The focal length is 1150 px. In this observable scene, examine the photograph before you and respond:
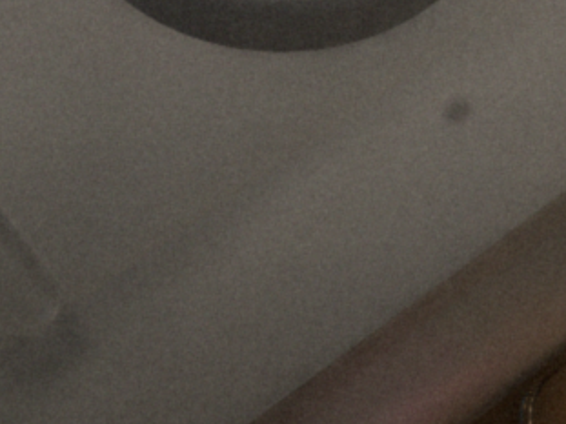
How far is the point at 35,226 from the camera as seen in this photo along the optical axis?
0.383 feet

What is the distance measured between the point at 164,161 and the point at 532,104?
0.040 metres

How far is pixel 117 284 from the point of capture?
0.114 meters

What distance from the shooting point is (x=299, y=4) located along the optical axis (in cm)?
12.2

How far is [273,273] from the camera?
0.115 meters

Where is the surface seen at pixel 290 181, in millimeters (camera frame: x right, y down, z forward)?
(1, -3, 121)

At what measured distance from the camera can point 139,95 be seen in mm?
125

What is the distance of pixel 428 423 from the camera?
190 mm

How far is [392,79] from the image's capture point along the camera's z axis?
12.7 centimetres

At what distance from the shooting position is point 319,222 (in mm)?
118

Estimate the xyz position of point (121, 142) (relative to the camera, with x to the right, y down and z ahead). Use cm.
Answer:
(-1.7, -0.7, 12.2)

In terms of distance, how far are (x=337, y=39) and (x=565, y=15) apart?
2.6cm

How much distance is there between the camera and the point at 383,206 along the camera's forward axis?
12.0 centimetres

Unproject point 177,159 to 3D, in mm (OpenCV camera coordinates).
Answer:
(-11, -5, 121)
